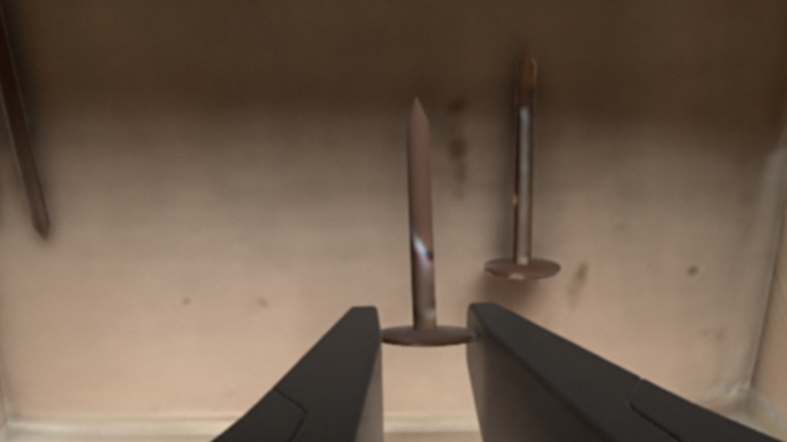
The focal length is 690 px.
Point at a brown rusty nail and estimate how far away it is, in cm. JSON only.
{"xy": [522, 211], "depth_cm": 13.7}
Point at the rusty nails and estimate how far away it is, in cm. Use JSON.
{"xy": [0, 52], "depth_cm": 13.1}
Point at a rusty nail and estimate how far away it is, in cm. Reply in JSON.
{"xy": [421, 289], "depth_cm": 10.2}
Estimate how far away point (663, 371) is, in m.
0.157
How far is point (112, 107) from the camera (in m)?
0.138
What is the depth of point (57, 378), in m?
0.161
